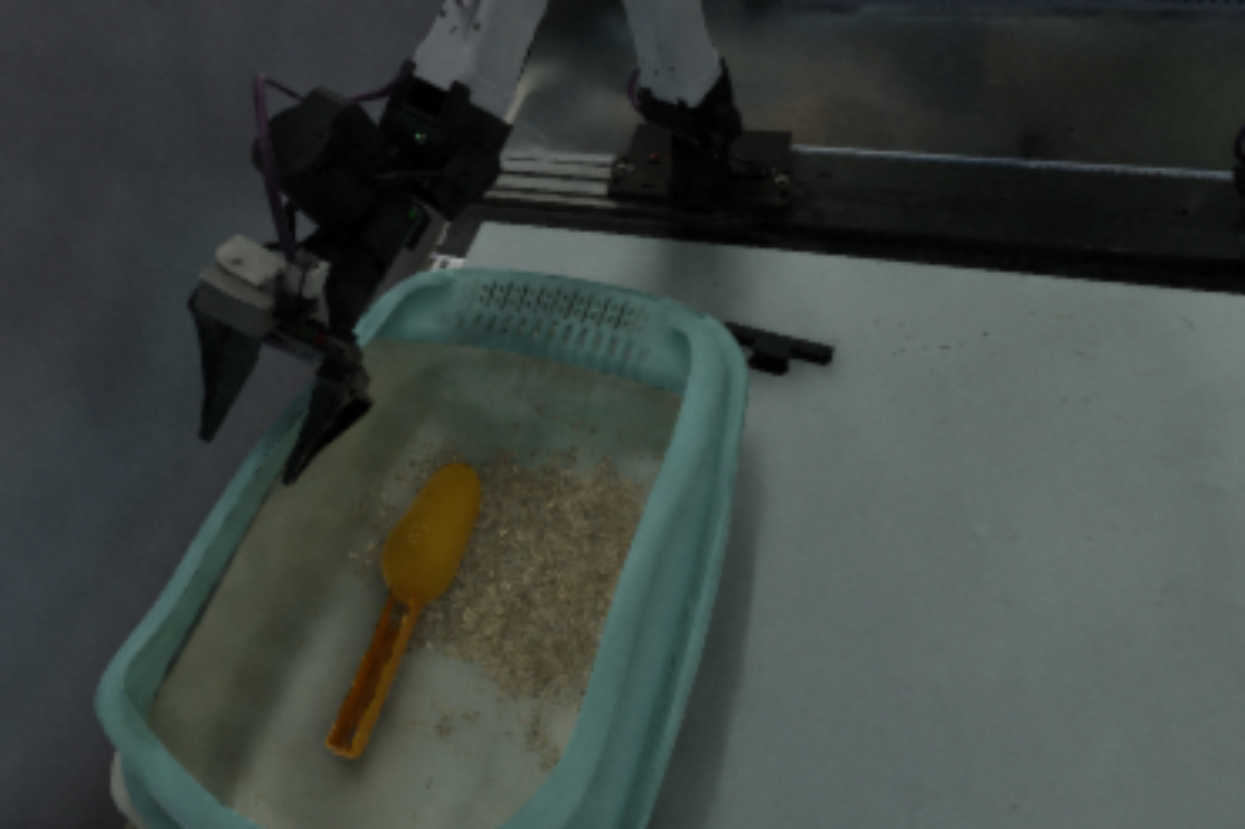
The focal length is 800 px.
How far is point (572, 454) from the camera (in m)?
0.688
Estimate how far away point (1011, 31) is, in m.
1.027
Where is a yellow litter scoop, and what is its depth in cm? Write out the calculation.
Position in the image: (427, 568)
Edges: (325, 747), (466, 467)
Span in the image = sqrt((466 - 325)**2 + (747 - 467)**2) = 313 px
Physical span ~ 22.6 cm
Depth = focal length * physical span / span in the image = 800 * 22.6 / 313 = 57.8 cm
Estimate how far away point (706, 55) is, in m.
0.737
